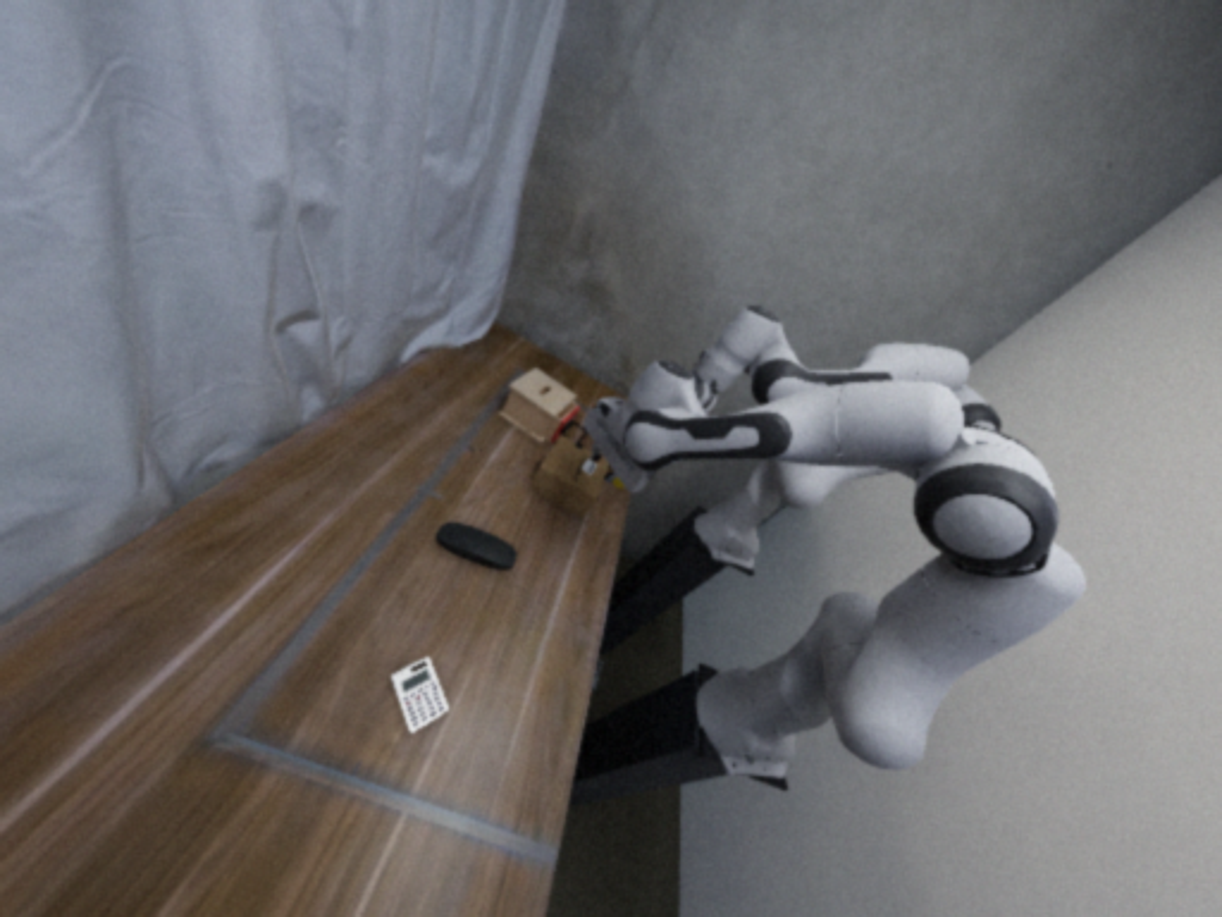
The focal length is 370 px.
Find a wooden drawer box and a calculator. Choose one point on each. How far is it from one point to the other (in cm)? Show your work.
Wooden drawer box: at (545, 404), depth ≈ 101.3 cm
Calculator: at (416, 710), depth ≈ 54.5 cm
Offset in the image plane ≈ 52.8 cm
Depth offset = 101.3 − 54.5 = 46.8 cm
Straight-line distance = √(offset in the image plane² + depth offset²) = √(52.8² + 46.8²) = 70.6 cm
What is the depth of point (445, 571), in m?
0.703
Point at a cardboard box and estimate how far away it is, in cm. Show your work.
Position in the image: (559, 478)
Opposite edges: (544, 461), (598, 492)
Size in pixels = √((598 − 544)² + (492 − 461)²) = 62 px
True size ≈ 15.3 cm
Depth = focal length × true size ÷ size in pixels = 370 × 15.3 ÷ 62 = 91.3 cm
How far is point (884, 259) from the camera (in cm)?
107.8
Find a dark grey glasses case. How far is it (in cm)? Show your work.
Position in the image: (466, 545)
Opposite edges: (437, 530), (515, 561)
Size in pixels = √((515 − 437)² + (561 − 530)²) = 84 px
True size ≈ 16.2 cm
Depth = focal length × true size ÷ size in pixels = 370 × 16.2 ÷ 84 = 71.4 cm
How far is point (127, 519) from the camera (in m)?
0.500
